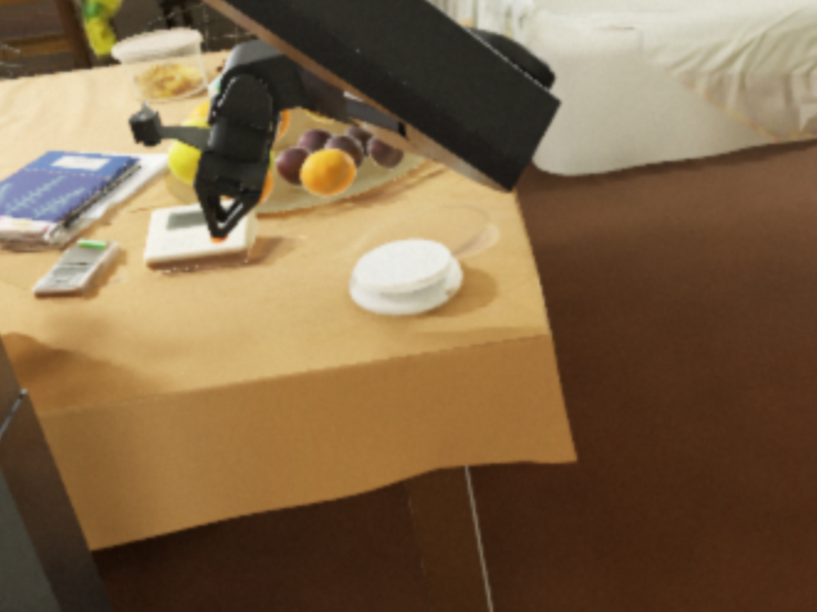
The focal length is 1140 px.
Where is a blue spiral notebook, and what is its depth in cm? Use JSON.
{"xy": [43, 187], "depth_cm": 158.8}
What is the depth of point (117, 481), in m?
1.198
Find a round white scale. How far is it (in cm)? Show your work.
Pixel: (439, 276)
Edges: (351, 277), (462, 277)
Size in pixels = 462 - 351 = 111 px
Real size ≈ 12.5 cm
Distance from the camera = focal length * real size / size in pixels = 1140 * 12.5 / 111 = 128.4 cm
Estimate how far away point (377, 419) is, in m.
1.205
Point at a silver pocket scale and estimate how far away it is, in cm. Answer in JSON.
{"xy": [33, 251], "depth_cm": 143.1}
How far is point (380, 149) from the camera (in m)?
1.575
